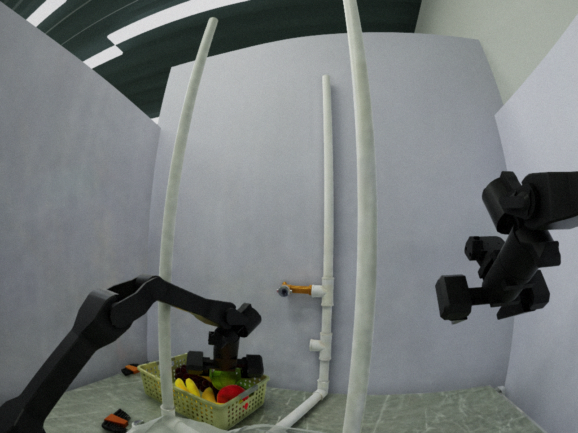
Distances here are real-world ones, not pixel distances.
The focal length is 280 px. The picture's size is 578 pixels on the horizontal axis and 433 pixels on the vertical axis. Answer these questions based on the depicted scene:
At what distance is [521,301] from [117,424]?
0.773 meters

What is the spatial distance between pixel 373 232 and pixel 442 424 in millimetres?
531

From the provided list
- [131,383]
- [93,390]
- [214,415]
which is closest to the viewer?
[214,415]

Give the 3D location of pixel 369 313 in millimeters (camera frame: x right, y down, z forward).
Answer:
(95, 114, 302)

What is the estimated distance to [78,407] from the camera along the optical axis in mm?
392

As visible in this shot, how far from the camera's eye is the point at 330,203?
28.96 inches

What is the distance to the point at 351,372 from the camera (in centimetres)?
29.6

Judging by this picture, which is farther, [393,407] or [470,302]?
[393,407]

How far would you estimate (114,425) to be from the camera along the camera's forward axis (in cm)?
37.4

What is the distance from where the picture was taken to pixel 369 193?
32.5 centimetres

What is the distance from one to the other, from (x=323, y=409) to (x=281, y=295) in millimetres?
326

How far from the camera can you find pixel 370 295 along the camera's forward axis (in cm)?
30.5

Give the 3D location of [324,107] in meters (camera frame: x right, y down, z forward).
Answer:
(0.109, -0.332, 0.790)

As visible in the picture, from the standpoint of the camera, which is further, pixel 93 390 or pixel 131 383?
pixel 131 383

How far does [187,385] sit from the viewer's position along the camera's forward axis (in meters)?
0.567

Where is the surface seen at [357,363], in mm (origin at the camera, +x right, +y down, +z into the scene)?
(83, 177, 294)

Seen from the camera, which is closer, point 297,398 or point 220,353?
point 220,353

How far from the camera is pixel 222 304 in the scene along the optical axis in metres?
0.514

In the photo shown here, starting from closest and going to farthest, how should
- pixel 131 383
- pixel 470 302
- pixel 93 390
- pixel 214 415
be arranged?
1. pixel 470 302
2. pixel 214 415
3. pixel 93 390
4. pixel 131 383

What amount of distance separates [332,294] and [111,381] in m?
0.684

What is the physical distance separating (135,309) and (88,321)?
7.4 cm

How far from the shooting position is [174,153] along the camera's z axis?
1.675ft

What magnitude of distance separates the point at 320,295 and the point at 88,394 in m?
0.678
